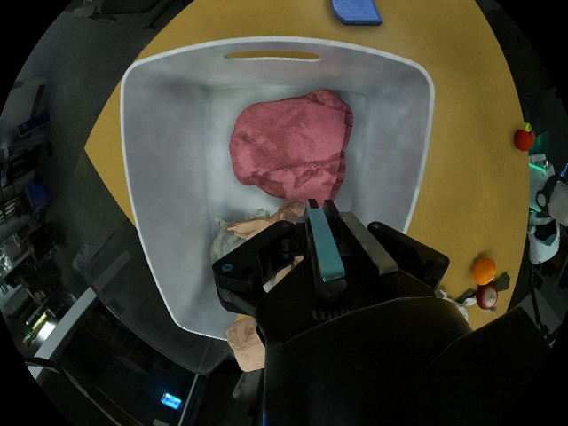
Query: How far is the dark pink cloth at column 298, row 143 in front of your fingers, counting only the gripper's forward direction? Tell me briefly.
Result: I'd say 9.7 cm.
Query: What forward advance puts the fingertips level with pixel column 401, row 182? Tell me briefly.
Result: 1.1 cm or so.
Query: Gripper pointing at the dark pink cloth at column 298, row 143 with under 3 cm of offset from its axis?
Result: no
Query: Which is nearer to the fingertips of the gripper, pixel column 359, row 194 or pixel column 262, row 172? Tell me briefly.
Result: Pretty sure it's pixel column 262, row 172.
Query: For the gripper to line up with pixel column 401, row 182, what vertical move in the gripper's own frame is needed? Tell me briefly.
Result: 2.4 cm up in the wrist view.
